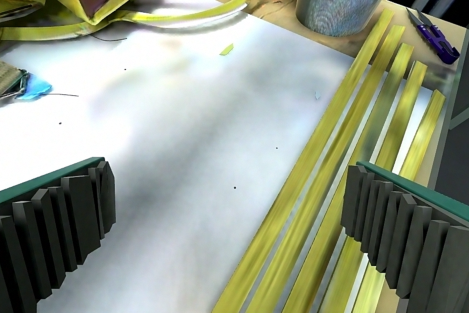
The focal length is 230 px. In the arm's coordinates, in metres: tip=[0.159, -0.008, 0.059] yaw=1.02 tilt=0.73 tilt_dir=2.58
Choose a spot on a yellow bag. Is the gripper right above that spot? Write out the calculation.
Yellow bag: at (104, 9)
Going straight down, the gripper lands at: (231, 235)
Offset right in the picture ≈ -0.130 m
Offset up in the picture ≈ 0.205 m
Picture right, in the arm's axes = (cos(yaw), sin(yaw)) = (cos(1.02), sin(1.02)) = (0.523, 0.852)
Picture up, in the arm's axes = (-sin(yaw), cos(yaw)) = (-0.852, 0.523)
Move = offset right × picture right + offset up × picture up = -0.130 × (0.523, 0.852) + 0.205 × (-0.852, 0.523) = (-0.243, -0.004) m
Target = tip + move = (0.159, -0.008) + (-0.243, -0.004) = (-0.084, -0.012) m
Length of the move = √((-0.243)² + (-0.004)²) = 0.243 m
Lined up (within 0.02 m)? 0.243 ≥ 0.02, so no
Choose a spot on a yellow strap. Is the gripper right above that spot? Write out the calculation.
Yellow strap: at (410, 95)
Going straight down, the gripper lands at: (231, 235)
Offset right in the picture ≈ 0.177 m
Offset up in the picture ≈ 0.136 m
Picture right, in the arm's axes = (cos(yaw), sin(yaw)) = (cos(1.02), sin(1.02)) = (0.523, 0.852)
Picture up, in the arm's axes = (-sin(yaw), cos(yaw)) = (-0.852, 0.523)
Move = offset right × picture right + offset up × picture up = 0.177 × (0.523, 0.852) + 0.136 × (-0.852, 0.523) = (-0.023, 0.222) m
Target = tip + move = (0.159, -0.008) + (-0.023, 0.222) = (0.136, 0.214) m
Length of the move = √((-0.023)² + 0.222²) = 0.223 m
Lined up (within 0.02 m)? 0.223 ≥ 0.02, so no
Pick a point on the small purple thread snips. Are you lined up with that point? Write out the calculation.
Small purple thread snips: at (447, 51)
Going straight down, the gripper lands at: (231, 235)
Offset right in the picture ≈ 0.243 m
Offset up in the picture ≈ 0.203 m
Picture right, in the arm's axes = (cos(yaw), sin(yaw)) = (cos(1.02), sin(1.02)) = (0.523, 0.852)
Picture up, in the arm's axes = (-sin(yaw), cos(yaw)) = (-0.852, 0.523)
Move = offset right × picture right + offset up × picture up = 0.243 × (0.523, 0.852) + 0.203 × (-0.852, 0.523) = (-0.046, 0.313) m
Target = tip + move = (0.159, -0.008) + (-0.046, 0.313) = (0.113, 0.305) m
Length of the move = √((-0.046)² + 0.313²) = 0.316 m
Lined up (within 0.02 m)? 0.316 ≥ 0.02, so no
